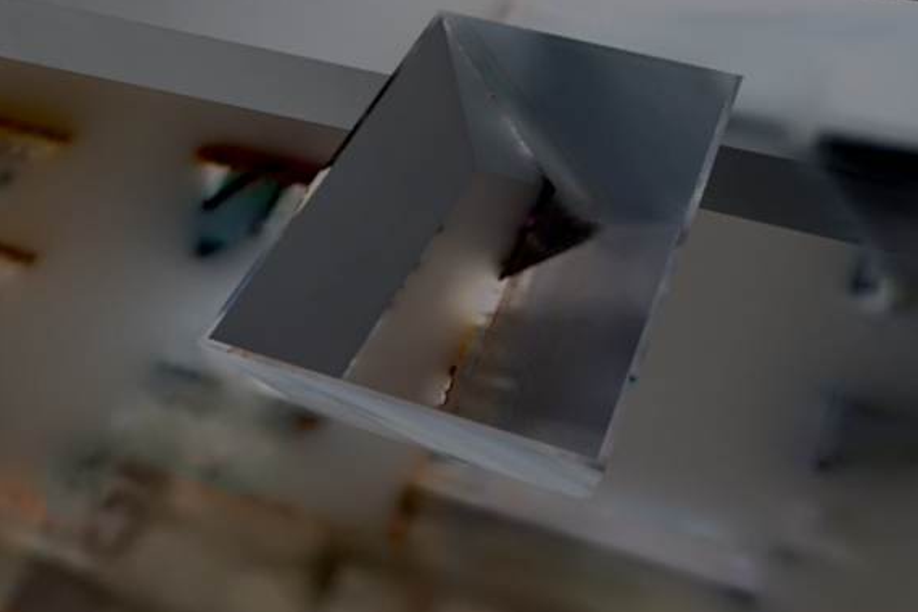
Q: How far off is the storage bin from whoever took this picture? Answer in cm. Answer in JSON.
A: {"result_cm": 72.5}
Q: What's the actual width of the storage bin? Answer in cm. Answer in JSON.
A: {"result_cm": 35.6}
